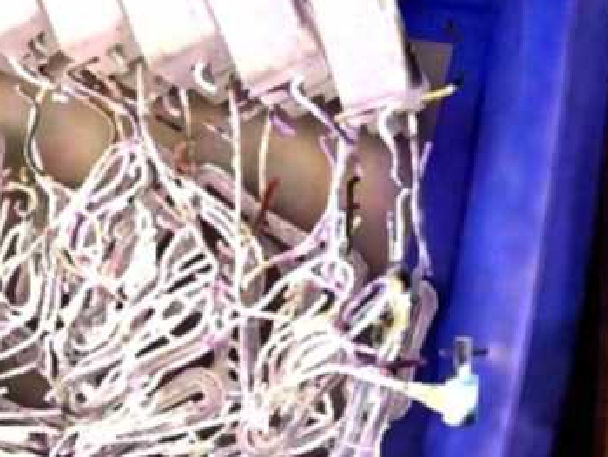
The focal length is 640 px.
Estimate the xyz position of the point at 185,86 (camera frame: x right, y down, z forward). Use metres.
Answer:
(-0.043, -0.049, 0.217)

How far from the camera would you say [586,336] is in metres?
0.249

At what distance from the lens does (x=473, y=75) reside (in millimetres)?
247

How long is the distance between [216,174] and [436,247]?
0.091 metres

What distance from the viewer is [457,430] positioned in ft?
0.671

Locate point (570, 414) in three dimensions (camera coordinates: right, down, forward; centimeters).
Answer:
(11.2, 8.2, 24.8)

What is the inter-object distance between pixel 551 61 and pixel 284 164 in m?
0.121

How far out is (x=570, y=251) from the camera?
6.05 inches

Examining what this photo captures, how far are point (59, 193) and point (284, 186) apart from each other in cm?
9.4

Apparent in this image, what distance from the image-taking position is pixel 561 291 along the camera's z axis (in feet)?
0.505

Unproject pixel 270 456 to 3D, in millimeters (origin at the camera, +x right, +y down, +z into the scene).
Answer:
(-14, 81, 218)

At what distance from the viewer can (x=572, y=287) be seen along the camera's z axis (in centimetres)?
15.4

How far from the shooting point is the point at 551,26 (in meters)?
0.170

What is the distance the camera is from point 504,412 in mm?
161

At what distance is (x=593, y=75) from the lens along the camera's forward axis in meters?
0.153
